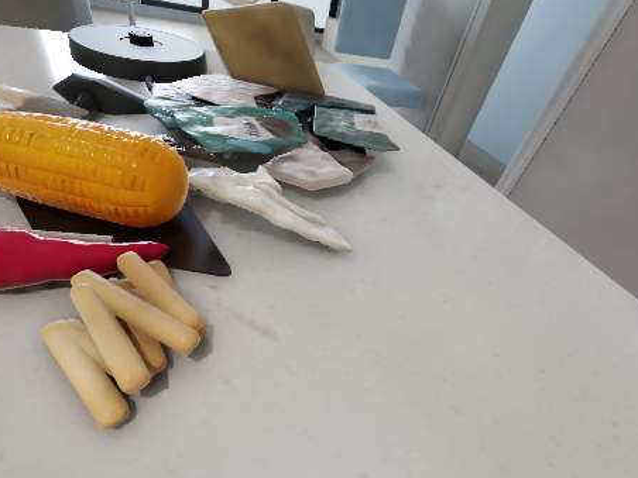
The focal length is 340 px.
**Tell me how far into the scene the yellow toy corn cob located at column 33, row 171 sits, measured from the camera.**
16.3 centimetres

**The pinkish-white packet located at column 222, row 89 — depth?**
32.0 centimetres

**what is distance of the toy fries located at column 130, row 313 to the camera**
13.4 centimetres

**Tell me how far into the scene the green packet located at column 235, row 136 sits, measured from the camera.**
24.8 centimetres

**Report the point-to-point distance between the pinkish-white packet located at column 222, row 89 and the yellow toy corn cob located at column 33, row 171.**
19.5 centimetres

**Tell me the distance from the viewpoint to the spot at column 209, row 282.**
17.2 centimetres

